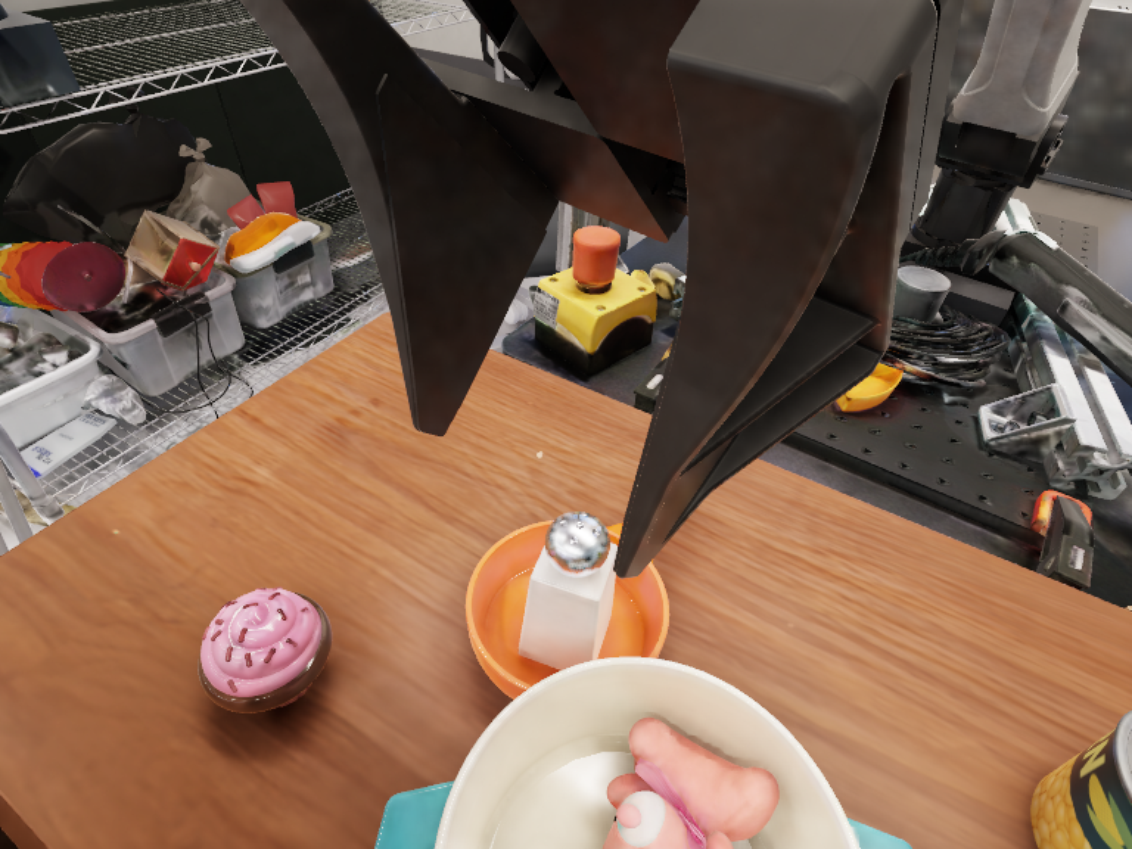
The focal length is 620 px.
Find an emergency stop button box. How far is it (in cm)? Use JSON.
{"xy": [591, 335], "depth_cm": 49.1}
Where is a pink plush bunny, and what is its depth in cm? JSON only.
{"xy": [687, 808], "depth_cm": 21.7}
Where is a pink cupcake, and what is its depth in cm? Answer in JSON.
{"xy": [270, 643], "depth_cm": 23.9}
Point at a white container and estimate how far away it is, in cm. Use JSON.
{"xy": [569, 551], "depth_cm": 23.1}
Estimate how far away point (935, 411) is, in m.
0.485
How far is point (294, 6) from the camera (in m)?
0.106
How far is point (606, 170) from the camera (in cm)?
14.0
